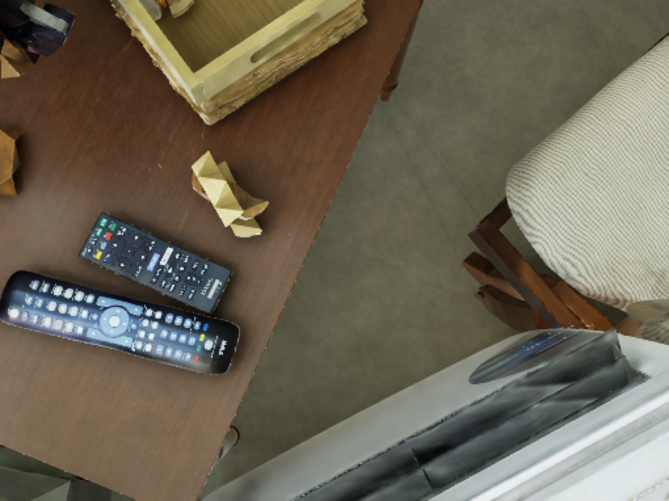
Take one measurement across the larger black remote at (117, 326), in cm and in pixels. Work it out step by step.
True size ~ 4.7 cm
Edges: (112, 348), (125, 296)
Size in the image = sqrt((125 - 112)**2 + (348 - 296)**2) = 54 px
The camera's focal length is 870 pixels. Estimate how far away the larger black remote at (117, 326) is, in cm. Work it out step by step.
Distance from the camera = focal length * true size / size in the image = 870 * 4.7 / 54 = 75.7 cm
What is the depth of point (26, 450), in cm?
76.0
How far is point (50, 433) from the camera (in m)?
0.77
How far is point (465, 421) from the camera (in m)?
0.65
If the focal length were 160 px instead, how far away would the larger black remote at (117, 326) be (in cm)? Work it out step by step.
Distance from the camera = focal length * true size / size in the image = 160 * 4.7 / 54 = 13.9 cm
